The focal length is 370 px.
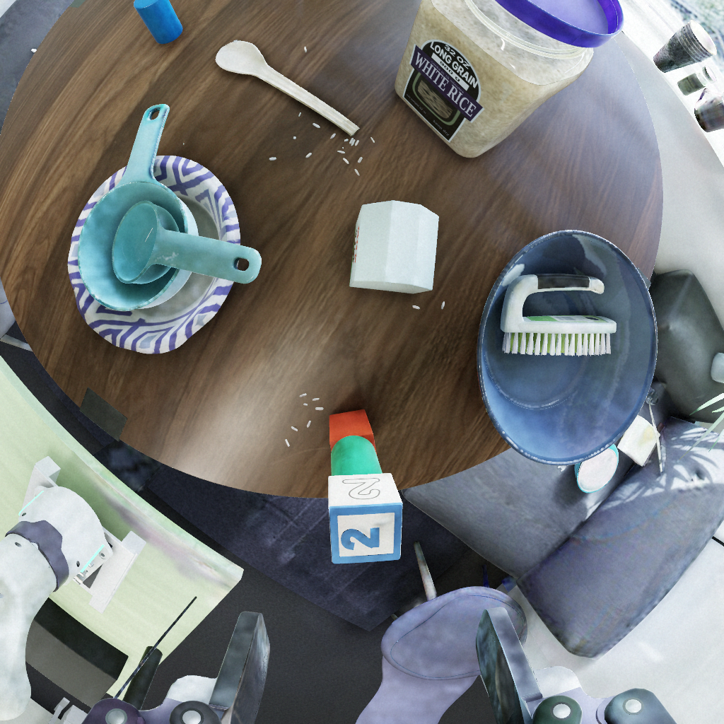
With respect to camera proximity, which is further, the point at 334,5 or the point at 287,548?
the point at 287,548

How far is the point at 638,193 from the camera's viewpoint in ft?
0.952

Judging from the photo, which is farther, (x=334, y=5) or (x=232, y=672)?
(x=334, y=5)

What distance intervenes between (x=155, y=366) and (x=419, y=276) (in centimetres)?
22.1

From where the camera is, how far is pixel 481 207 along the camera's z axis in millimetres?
280

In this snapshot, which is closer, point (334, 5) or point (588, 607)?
point (334, 5)

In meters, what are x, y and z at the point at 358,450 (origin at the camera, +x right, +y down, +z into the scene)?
(-0.002, 0.051, 0.207)

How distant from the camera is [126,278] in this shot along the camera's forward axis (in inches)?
9.15

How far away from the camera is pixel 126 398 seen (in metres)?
0.276

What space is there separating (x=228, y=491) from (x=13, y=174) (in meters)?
1.404

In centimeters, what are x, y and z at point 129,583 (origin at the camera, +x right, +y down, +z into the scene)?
(-48.2, 46.0, 56.5)

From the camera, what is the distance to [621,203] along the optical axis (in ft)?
0.951

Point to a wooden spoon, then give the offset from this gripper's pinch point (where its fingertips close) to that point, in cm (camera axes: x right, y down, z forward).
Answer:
(252, 60), offset (-10.0, -35.1, 14.0)

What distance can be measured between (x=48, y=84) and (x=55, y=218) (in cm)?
18.2

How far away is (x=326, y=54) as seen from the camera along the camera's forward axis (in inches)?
9.77

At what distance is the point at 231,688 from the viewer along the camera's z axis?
61 millimetres

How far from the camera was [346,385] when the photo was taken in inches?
11.44

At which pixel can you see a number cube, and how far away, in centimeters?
(379, 527), 14.5 centimeters

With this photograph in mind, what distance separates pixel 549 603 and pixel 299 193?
1.392 m
